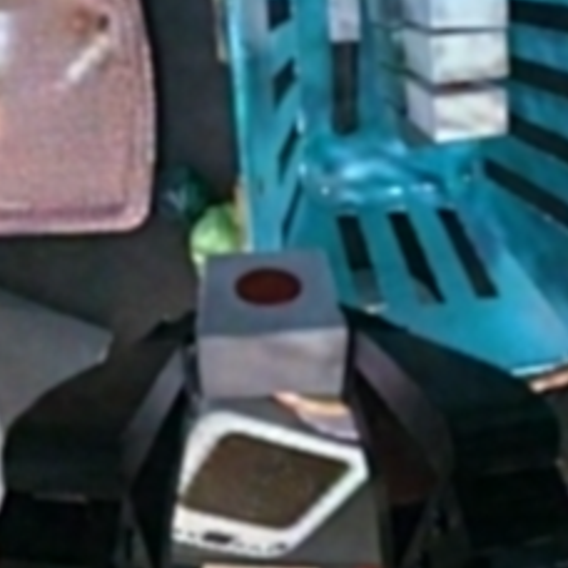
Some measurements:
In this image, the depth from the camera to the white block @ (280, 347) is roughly 5 inches.
